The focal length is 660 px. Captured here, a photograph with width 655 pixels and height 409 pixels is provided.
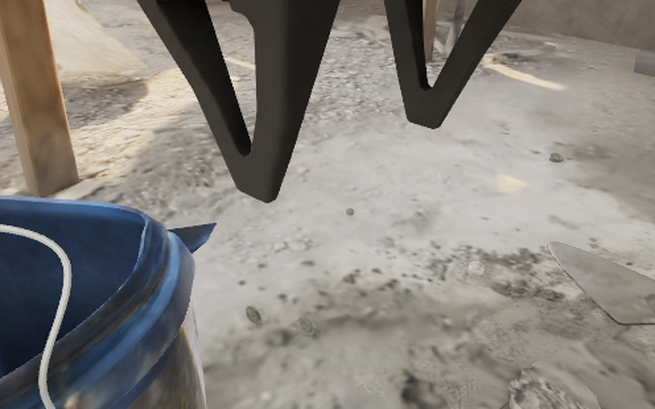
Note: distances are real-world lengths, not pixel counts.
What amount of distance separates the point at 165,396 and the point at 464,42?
217 millimetres

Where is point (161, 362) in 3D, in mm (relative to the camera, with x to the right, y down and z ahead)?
(-79, 75, 314)

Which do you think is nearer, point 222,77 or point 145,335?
point 222,77

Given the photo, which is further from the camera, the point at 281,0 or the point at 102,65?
the point at 102,65

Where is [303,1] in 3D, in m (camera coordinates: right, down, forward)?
(-0.005, -0.044, 0.144)

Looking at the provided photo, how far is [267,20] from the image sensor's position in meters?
0.148

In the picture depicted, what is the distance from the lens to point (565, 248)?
0.835m

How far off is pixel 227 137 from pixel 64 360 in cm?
12.6

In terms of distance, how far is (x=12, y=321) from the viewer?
42.5cm

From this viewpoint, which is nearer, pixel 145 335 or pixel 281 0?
pixel 281 0

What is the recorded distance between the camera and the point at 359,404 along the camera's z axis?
0.582 metres

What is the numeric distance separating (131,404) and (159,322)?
3.8 cm

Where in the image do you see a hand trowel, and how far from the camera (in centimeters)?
(623, 294), 74.3 centimeters

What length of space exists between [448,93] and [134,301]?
161mm

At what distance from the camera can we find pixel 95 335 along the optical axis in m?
0.269

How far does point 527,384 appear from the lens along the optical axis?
60.0 centimetres

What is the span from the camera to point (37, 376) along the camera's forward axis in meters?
0.249

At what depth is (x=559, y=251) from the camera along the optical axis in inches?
32.65
